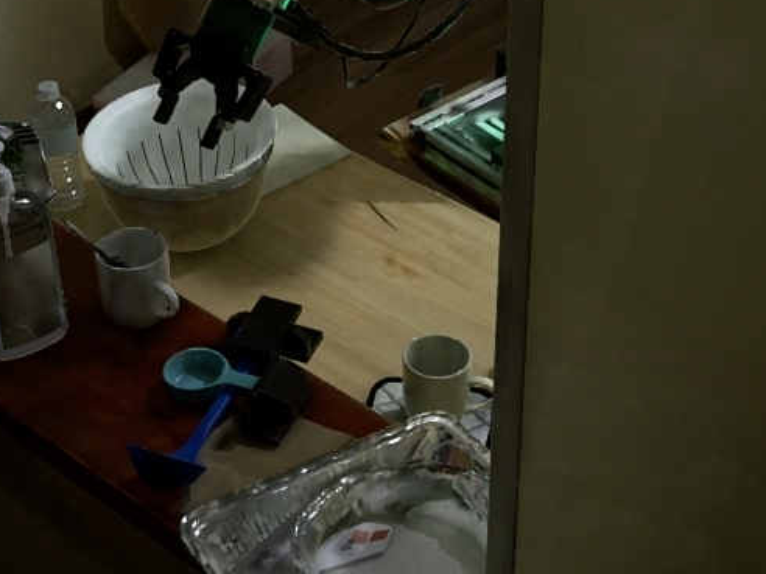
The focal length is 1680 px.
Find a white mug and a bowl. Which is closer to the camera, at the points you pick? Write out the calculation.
White mug: at (150, 279), depth ≈ 190.7 cm
Bowl: at (195, 221), depth ≈ 224.8 cm
Comparison: 190.7 < 224.8
Closer: white mug
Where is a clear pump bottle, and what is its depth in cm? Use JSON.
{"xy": [21, 301], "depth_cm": 186.9}
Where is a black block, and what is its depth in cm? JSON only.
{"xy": [276, 315], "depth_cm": 190.9}
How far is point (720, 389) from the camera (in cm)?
118.5
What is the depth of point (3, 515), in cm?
212.2
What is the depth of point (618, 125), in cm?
114.0
